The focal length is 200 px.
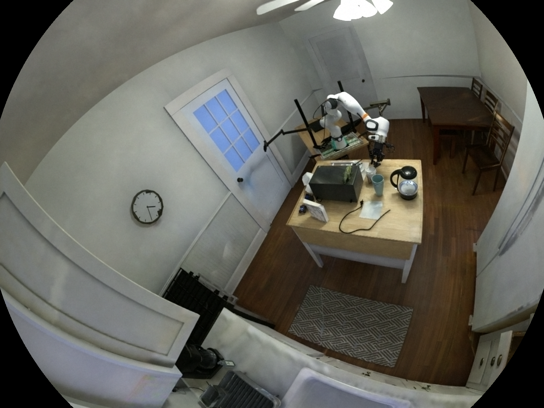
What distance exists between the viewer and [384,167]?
57.47 inches

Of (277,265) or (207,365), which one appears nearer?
(207,365)

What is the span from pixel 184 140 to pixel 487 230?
3.05m

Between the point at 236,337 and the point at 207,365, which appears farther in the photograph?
the point at 236,337

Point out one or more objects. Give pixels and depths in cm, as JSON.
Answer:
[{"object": "dining table", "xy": [464, 117], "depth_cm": 146.8}, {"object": "glass electric kettle", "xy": [406, 175], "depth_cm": 104.4}, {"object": "chair", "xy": [477, 154], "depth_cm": 135.3}, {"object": "cupboard door", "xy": [88, 282], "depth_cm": 38.5}, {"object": "dark grey toaster oven", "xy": [334, 189], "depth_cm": 137.0}, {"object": "rug", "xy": [361, 339], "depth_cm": 136.9}]

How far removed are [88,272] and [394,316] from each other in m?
2.12

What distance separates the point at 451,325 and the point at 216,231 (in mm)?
2676

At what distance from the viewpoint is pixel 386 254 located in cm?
121.8

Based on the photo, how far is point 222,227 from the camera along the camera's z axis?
2.27 meters

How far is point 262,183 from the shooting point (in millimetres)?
2768

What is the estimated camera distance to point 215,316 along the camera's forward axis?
1253 mm

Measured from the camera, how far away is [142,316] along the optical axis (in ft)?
1.71

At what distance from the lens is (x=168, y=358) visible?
0.56 meters

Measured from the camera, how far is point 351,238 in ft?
4.19

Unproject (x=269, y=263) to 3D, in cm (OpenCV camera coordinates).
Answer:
(-3.6, 77.9, 249.9)

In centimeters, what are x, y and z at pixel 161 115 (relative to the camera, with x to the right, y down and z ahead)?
(-107.2, -86.1, 156.5)

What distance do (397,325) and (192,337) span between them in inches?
69.06
